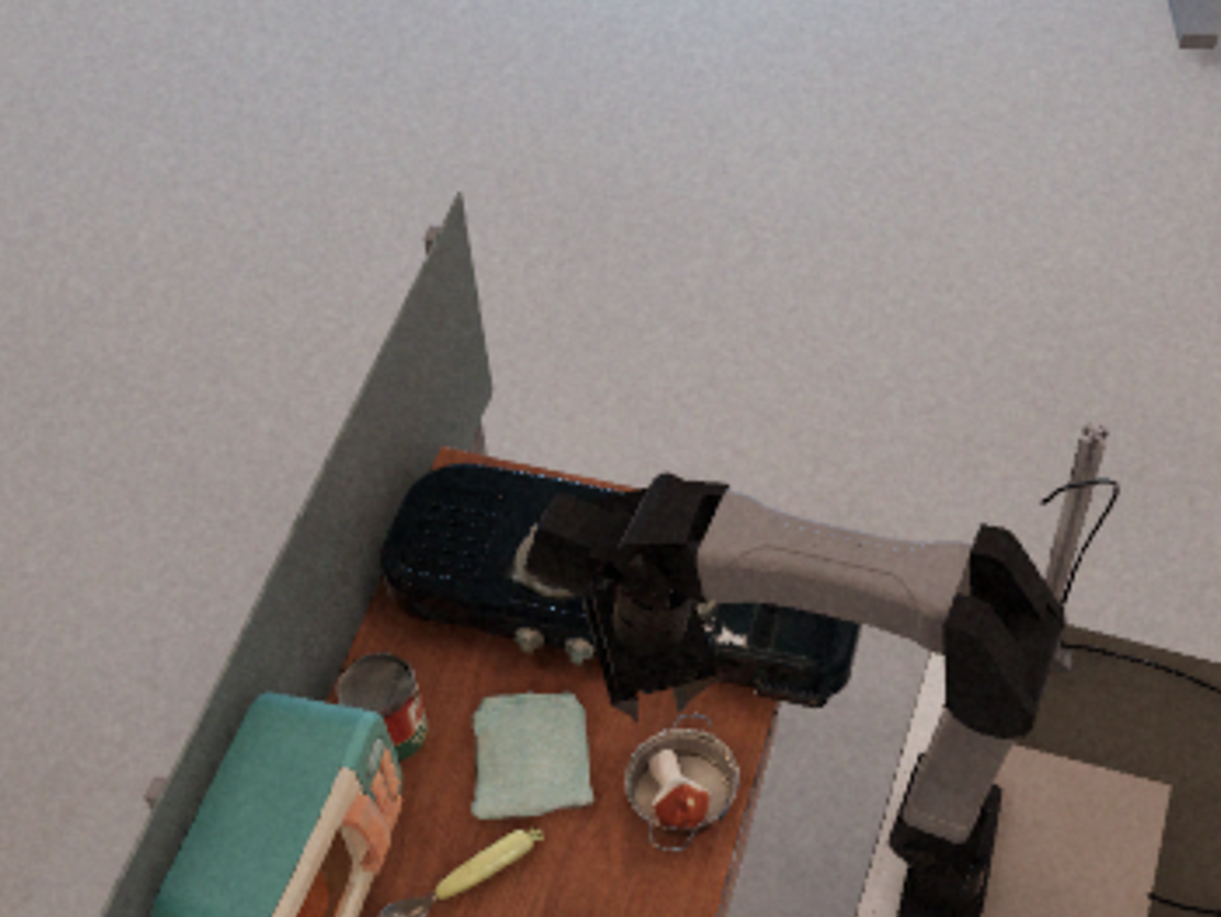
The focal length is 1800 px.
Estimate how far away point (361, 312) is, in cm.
283.9
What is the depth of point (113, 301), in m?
2.82
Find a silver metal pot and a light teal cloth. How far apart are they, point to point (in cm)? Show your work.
Silver metal pot: pixel (692, 744), depth: about 161.3 cm
Light teal cloth: pixel (514, 779), depth: about 158.5 cm
Difference across the image: about 15.6 cm
Depth difference = 161.3 - 158.5 = 2.8 cm
Straight-line distance = sqrt(difference across the image^2 + depth difference^2) = sqrt(15.6^2 + 2.8^2) = 15.8 cm
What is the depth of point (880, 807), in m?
2.40
